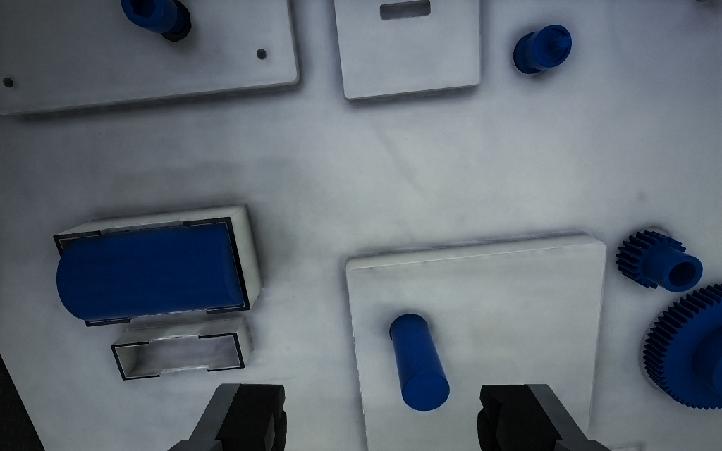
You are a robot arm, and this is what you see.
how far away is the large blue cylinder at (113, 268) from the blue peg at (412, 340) Approximately 10.9 cm.
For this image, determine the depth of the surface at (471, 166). Approximately 14.6 cm.
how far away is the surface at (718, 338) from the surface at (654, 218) Approximately 6.0 cm.
